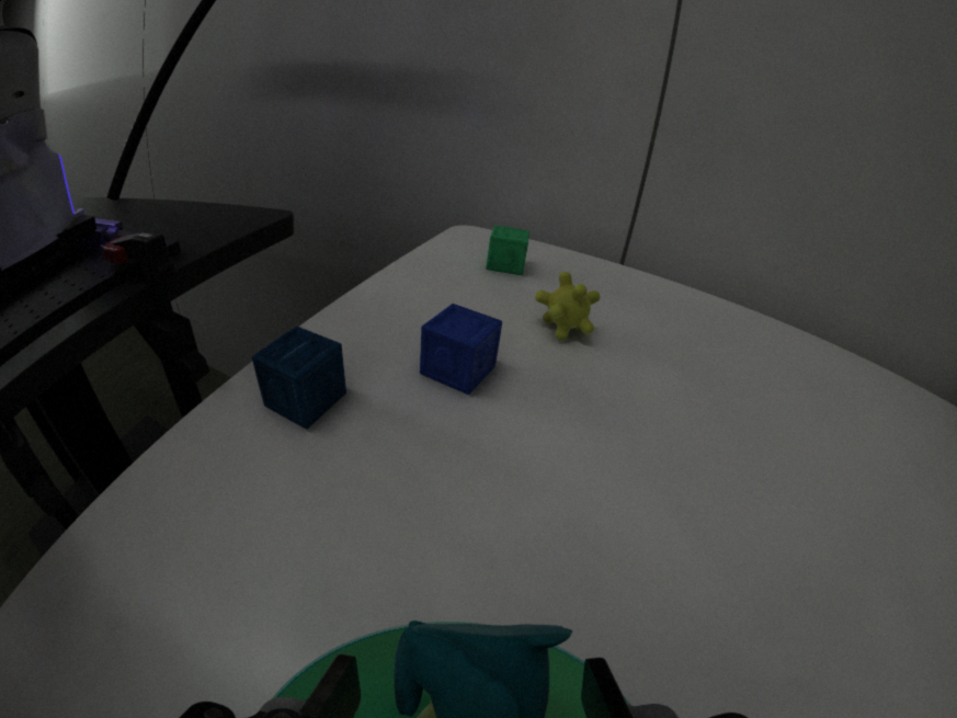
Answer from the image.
1. Fingertips: closer than 60 centimeters to the blue cube at column 467, row 351? (Y/N)
Y
2. Still short of the dark teal cube at column 306, row 356 after the jaws advance 10 centimeters straight ahead? (Y/N)
Y
3. How far away from the fingertips is the yellow spiky toy at column 568, row 314? Round it.
~38 centimeters
4. Find the depth of the point at column 842, row 662. Round it.
~18 centimeters
5. Right or left: which way to slide the gripper toward the dark teal cube at column 306, row 356?
Left
6. Compute the up-down displacement of the dark teal cube at column 306, row 356 from the gripper's pointing axis in the gripper's frame. Round it.
14 centimeters up
7. State the gripper-frame displacement from the fingertips to the point at column 130, row 307. Round it.
30 centimeters left, 18 centimeters up, 13 centimeters forward
8. Estimate the distance from the camera to the point at column 718, row 380. Round it.
~45 centimeters
